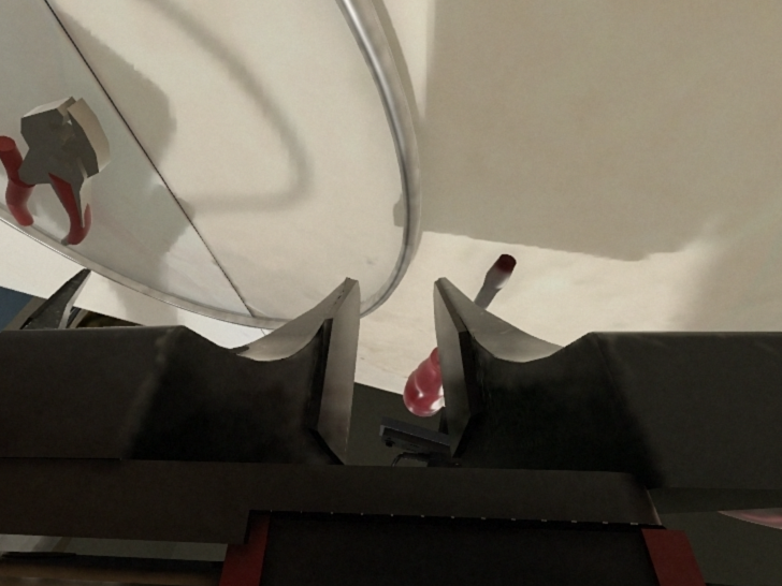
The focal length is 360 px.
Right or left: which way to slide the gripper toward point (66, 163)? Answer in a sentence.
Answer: Horizontally, point (66, 163) is offset from the gripper to the left.
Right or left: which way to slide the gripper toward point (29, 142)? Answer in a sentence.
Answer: To center on point (29, 142), the arm must translate left.
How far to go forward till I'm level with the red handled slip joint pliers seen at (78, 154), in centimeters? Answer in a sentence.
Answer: The forward offset of the red handled slip joint pliers seen at (78, 154) from the gripper's fingertips along the approach axis is 6.3 cm.
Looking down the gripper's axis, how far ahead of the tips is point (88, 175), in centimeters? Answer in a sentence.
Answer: The forward distance from the fingertips along the gripper's pointing direction to point (88, 175) is 6.5 cm.
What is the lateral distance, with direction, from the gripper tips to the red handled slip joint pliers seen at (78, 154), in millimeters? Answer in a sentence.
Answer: In the left-right direction, the red handled slip joint pliers seen at (78, 154) is displaced from the claw by 153 mm to the left.
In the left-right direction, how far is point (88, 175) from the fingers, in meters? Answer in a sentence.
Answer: The left-right offset of point (88, 175) with respect to the end effector is 0.159 m to the left.
